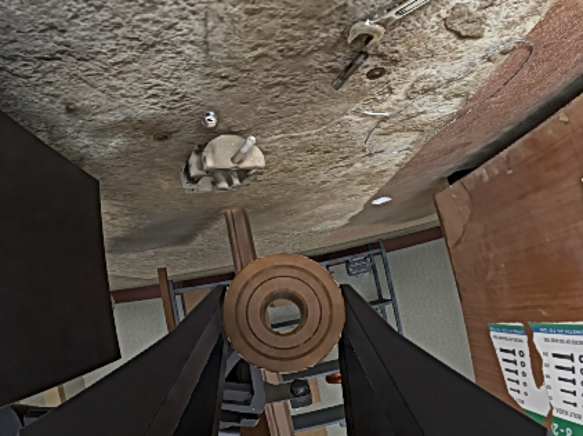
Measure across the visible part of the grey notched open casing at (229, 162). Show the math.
Real span ≈ 10.7 cm
Opposite edges: (183, 165), (264, 161)
Span in the image = √((264 - 183)² + (165 - 161)²) = 81 px
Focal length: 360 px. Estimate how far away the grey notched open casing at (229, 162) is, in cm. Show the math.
Depth = focal length × real span / span in the image = 360 × 10.7 / 81 = 47.6 cm
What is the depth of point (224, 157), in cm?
44.5
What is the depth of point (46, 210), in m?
0.268
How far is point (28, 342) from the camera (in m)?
0.198
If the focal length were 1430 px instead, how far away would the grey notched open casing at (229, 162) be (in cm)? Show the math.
Depth = focal length × real span / span in the image = 1430 × 10.7 / 81 = 188.9 cm
